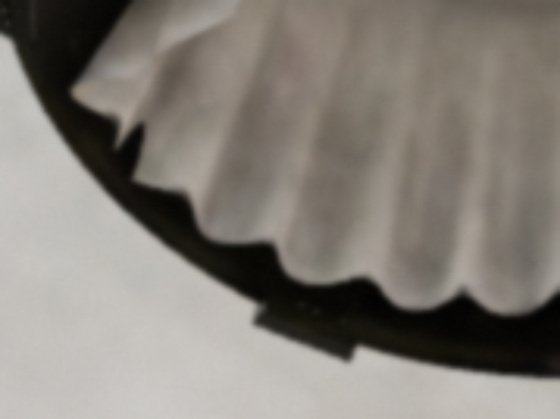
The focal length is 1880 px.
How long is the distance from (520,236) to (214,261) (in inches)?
1.86

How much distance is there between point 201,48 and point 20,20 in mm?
43

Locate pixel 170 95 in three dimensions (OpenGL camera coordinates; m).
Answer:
(-0.016, 0.017, -0.273)

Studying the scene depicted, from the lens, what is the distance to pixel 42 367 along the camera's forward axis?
15.23 inches

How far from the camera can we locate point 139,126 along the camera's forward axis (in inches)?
10.56

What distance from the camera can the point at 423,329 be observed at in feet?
0.913

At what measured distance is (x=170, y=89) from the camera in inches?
10.75

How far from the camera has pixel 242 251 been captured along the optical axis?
275mm

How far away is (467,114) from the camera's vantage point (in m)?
0.294

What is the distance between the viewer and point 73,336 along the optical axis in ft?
1.292

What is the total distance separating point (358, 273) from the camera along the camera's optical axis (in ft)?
0.896

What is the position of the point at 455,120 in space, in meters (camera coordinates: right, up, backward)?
(0.027, 0.014, -0.294)

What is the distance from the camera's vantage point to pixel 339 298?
278 mm

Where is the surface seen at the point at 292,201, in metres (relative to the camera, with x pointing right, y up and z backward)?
(0.002, 0.001, -0.277)
